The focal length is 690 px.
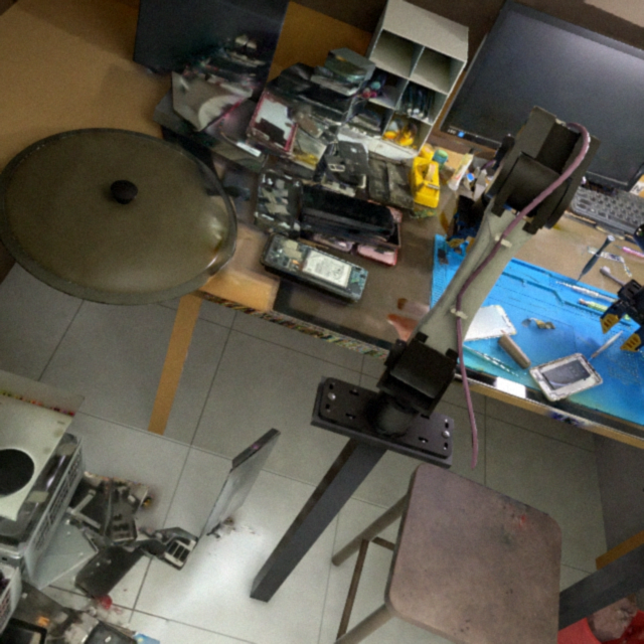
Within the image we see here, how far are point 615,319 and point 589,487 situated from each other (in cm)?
100.7

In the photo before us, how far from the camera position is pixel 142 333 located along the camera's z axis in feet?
6.104

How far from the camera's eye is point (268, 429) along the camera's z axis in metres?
1.798

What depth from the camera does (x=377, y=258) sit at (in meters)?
1.199

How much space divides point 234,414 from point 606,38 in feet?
3.908

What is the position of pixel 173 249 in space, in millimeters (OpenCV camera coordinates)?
(-224, -110, 1038)

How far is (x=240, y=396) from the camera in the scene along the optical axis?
183.4 centimetres

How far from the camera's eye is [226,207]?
1.137 meters

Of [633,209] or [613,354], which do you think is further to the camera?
[633,209]

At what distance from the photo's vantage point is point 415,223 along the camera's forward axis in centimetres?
130.3

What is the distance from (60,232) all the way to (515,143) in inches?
25.08

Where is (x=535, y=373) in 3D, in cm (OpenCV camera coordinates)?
(35.5, 8.6, 114.4)

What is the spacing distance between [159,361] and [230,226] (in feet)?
2.632

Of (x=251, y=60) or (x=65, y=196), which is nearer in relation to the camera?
(x=65, y=196)

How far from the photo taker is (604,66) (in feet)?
4.237

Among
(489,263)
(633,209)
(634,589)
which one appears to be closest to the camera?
(489,263)

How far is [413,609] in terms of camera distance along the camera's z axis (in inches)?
43.05
